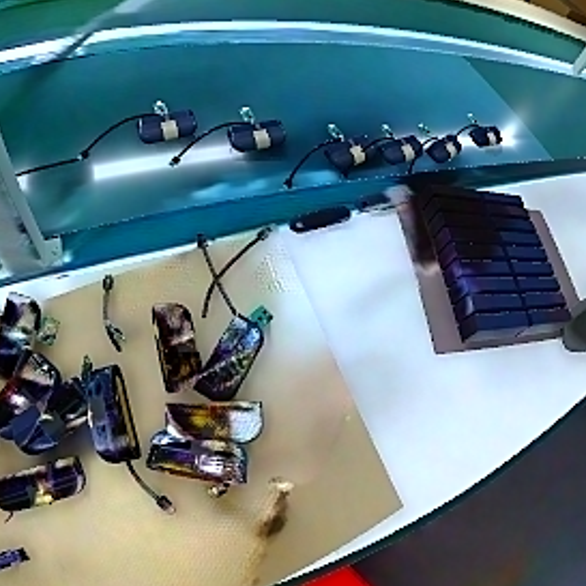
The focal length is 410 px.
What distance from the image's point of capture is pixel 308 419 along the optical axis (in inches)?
16.55

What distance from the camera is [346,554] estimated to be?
36.4 centimetres

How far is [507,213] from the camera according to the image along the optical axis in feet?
1.897

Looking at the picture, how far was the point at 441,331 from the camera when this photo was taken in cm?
50.4

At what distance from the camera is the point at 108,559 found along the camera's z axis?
12.26 inches

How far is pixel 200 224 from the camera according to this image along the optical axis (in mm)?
506

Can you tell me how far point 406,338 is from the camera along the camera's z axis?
49.4cm

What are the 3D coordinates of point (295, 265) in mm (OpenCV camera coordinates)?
(3, -34, 508)

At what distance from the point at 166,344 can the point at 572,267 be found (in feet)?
2.226

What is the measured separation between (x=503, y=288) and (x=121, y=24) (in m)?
0.921

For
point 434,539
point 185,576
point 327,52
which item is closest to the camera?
point 185,576

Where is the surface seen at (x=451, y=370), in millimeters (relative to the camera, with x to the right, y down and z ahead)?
(197, 100, 486)

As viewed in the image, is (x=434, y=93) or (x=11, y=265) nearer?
(x=11, y=265)

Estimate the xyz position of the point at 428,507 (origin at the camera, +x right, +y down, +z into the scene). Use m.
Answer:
(0.144, 0.242, 0.401)

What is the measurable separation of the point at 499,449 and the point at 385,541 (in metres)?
0.186

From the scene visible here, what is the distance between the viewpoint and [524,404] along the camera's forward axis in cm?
48.3

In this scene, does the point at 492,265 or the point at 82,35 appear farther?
the point at 82,35

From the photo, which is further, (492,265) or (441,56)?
(441,56)

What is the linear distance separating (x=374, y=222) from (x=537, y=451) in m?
1.254

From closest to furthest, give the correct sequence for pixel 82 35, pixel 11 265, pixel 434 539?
pixel 11 265, pixel 82 35, pixel 434 539

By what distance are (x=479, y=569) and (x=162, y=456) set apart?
1238 millimetres

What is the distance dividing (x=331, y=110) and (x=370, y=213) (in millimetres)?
272

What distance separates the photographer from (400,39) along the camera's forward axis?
93.8 centimetres
